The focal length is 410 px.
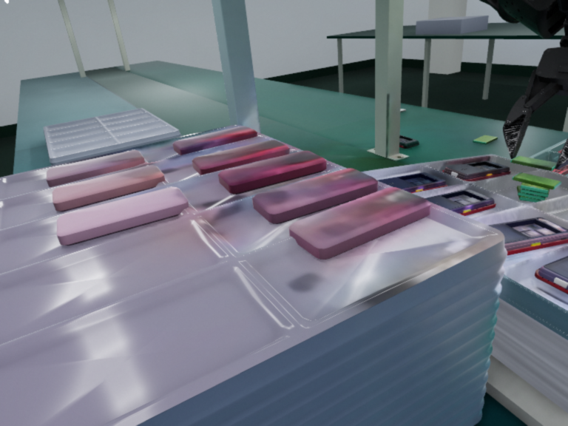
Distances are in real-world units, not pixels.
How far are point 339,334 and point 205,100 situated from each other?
1.811m

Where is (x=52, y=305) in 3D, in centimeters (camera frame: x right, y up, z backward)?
(-16.0, -6.4, -28.7)

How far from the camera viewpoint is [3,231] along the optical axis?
0.391 m

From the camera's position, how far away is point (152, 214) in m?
0.385

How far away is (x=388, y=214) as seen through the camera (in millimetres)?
331

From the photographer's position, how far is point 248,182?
43.0 centimetres

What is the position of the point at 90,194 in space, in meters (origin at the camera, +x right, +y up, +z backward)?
(-0.206, 0.020, -0.440)

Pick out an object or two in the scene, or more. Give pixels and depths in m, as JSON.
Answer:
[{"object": "pink phone", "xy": [159, 208], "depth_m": 0.387}, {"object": "green battery", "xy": [545, 166], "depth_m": 0.590}, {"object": "metal post", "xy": [392, 34], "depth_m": 0.873}]

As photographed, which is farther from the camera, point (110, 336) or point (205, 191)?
point (205, 191)

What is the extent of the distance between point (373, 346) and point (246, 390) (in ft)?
0.280

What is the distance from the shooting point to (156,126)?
4.372 feet

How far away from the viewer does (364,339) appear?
0.818 ft

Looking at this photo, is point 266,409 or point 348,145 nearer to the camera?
point 266,409

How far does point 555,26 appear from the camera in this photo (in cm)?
66.8

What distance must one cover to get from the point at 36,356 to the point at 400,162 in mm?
850

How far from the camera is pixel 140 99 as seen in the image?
2117 mm

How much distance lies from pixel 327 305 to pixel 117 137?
44.91 inches

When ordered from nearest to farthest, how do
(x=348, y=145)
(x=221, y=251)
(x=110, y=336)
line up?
(x=110, y=336)
(x=221, y=251)
(x=348, y=145)
